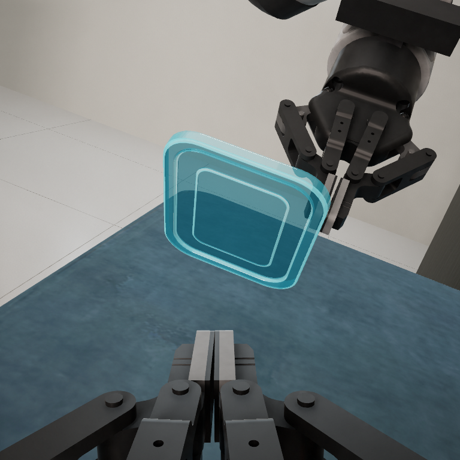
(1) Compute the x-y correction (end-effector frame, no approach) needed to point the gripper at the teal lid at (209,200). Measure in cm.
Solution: 0.9 cm left, 1.6 cm up
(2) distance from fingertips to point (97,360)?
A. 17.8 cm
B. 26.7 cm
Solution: B.
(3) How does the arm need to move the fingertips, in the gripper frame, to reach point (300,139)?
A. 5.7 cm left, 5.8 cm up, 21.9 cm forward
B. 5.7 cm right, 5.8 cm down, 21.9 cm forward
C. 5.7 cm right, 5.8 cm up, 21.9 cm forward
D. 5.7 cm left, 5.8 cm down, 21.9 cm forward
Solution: C.
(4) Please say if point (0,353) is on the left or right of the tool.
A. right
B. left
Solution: B.
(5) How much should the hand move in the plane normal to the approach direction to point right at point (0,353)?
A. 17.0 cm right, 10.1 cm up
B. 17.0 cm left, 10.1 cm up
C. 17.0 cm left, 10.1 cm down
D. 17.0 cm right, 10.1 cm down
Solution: C.
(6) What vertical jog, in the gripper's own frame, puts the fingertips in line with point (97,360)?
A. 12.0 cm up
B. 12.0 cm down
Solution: B.
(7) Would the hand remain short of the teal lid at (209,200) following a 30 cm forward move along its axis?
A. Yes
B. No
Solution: B.
